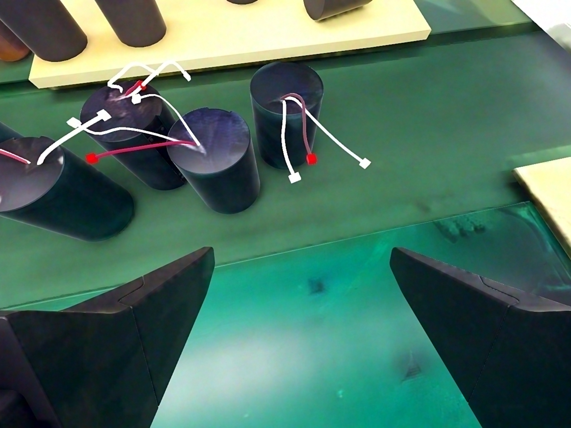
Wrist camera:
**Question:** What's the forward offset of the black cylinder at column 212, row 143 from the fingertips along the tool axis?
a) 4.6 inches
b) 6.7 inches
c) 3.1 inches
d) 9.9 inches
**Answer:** a

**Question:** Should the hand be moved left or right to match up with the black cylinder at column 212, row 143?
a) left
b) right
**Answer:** a

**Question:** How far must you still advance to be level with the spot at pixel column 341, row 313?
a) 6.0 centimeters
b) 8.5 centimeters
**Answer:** b

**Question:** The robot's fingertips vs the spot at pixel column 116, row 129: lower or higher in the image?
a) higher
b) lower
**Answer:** b

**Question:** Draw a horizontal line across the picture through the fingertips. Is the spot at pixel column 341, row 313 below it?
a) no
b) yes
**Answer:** b

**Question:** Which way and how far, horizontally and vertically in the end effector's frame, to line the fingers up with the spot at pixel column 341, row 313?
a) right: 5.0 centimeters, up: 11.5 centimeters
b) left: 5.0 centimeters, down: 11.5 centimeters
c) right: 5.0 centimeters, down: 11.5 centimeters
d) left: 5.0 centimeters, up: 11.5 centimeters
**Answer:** c

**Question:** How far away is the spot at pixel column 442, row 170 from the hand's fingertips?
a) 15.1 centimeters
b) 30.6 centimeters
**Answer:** b

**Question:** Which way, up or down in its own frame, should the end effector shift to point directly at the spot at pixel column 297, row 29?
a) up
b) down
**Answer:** a

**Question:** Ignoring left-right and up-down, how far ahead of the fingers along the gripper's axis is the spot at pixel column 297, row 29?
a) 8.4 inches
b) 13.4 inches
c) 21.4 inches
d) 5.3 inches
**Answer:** b

